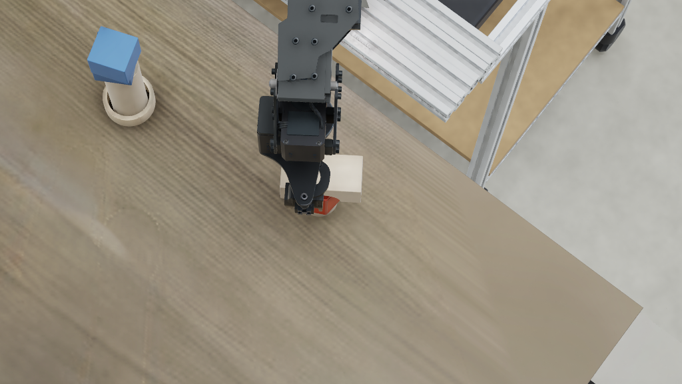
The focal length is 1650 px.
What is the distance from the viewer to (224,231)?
135.7cm

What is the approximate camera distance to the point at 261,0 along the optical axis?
201.3 centimetres

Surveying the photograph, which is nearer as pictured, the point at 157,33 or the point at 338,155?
the point at 338,155

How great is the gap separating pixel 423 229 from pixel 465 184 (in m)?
0.053

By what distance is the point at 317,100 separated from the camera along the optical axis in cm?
107.4

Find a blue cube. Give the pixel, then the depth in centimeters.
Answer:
[110,59], 124.5 centimeters

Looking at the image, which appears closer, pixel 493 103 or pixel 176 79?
pixel 176 79

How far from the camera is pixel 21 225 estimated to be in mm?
1355

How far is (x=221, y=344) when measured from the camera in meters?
1.329

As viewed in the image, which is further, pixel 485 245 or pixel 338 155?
pixel 485 245

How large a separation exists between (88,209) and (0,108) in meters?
0.117

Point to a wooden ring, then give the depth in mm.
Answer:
(118,120), 1371 mm

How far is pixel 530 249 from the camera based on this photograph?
1358mm

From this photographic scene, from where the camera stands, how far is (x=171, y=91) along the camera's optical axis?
54.81 inches

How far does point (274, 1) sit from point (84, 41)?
0.633 metres

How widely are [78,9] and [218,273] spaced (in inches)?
10.39

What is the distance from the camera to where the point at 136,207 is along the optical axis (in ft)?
4.468

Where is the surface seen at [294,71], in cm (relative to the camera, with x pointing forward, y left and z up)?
(107.0, 3.0, 7.8)

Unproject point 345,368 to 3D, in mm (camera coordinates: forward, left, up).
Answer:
(1326, -4, -142)
